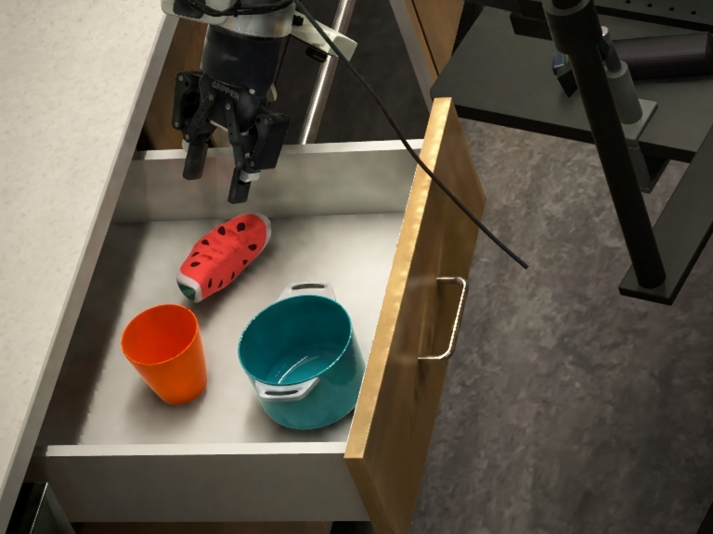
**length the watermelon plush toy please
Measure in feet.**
0.4 feet

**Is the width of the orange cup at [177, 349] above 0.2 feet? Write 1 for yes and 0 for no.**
1

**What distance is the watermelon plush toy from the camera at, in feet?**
10.3 feet

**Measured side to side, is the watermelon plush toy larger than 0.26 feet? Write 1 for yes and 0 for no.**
0

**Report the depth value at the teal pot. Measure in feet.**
10.1 feet

